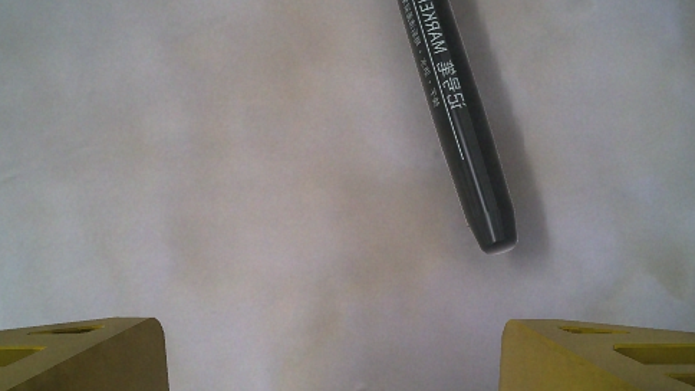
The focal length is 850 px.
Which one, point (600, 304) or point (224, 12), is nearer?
point (600, 304)

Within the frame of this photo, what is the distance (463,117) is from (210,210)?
0.186 feet

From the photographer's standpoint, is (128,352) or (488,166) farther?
(488,166)

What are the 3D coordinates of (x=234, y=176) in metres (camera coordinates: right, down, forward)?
(-0.024, -0.004, 0.182)

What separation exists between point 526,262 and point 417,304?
2.4cm

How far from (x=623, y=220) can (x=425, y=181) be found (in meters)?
0.04

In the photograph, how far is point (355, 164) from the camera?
18.2 centimetres

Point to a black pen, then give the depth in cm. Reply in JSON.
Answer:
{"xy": [444, 51], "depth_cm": 16.7}

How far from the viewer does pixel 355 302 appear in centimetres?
17.0

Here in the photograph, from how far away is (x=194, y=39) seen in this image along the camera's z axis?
19.5 centimetres

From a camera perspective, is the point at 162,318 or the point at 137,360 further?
the point at 162,318

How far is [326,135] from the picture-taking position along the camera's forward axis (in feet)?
0.61

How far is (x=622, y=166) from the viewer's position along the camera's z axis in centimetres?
18.0

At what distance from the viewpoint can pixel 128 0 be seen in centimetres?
20.0

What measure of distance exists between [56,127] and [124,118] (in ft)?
0.05

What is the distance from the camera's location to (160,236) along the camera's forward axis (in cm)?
17.7

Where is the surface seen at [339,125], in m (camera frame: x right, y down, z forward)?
(-0.002, -0.015, 0.186)

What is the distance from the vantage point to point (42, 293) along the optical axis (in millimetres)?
173
